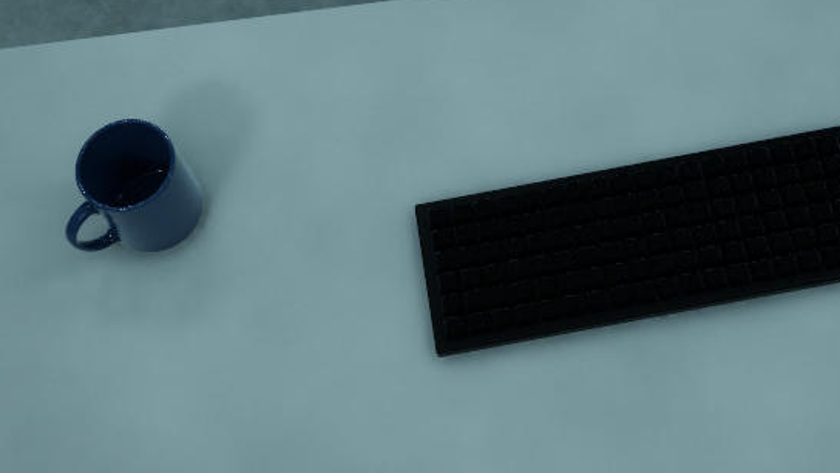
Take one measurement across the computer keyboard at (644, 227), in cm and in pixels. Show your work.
True size: about 13.1 cm
Endpoints: (633, 163), (661, 315)
Size in pixels = sqrt((661 - 633)^2 + (315 - 163)^2) = 155 px
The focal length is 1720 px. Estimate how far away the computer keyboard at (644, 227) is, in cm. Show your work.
Depth = focal length * true size / size in pixels = 1720 * 13.1 / 155 = 145.4 cm
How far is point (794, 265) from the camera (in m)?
1.356
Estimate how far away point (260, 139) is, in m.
1.461
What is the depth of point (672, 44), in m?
1.470
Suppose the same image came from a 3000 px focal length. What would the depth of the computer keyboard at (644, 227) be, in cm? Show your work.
Depth = focal length * true size / size in pixels = 3000 * 13.1 / 155 = 253.5 cm
